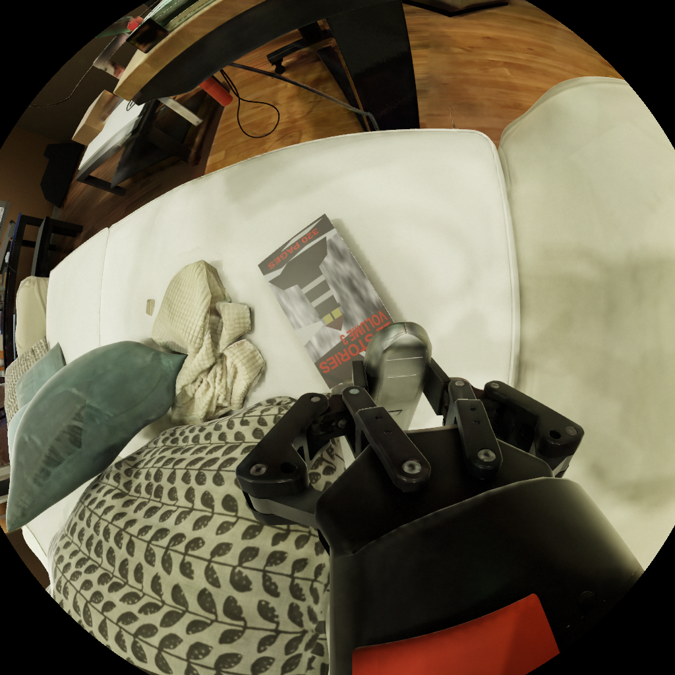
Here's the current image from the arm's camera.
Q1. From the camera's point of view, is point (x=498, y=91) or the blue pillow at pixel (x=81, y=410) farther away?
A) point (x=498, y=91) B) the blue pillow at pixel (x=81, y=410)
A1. A

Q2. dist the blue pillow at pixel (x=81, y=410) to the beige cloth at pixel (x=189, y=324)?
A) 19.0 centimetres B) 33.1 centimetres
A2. A

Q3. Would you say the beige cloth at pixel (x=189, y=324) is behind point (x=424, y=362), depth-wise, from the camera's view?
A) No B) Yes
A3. B

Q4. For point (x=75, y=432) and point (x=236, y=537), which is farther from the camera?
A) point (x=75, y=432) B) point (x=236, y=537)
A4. A

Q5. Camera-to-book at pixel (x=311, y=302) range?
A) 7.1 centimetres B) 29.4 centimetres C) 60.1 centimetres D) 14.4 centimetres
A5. B

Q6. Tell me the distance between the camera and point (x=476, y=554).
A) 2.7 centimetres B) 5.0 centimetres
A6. A

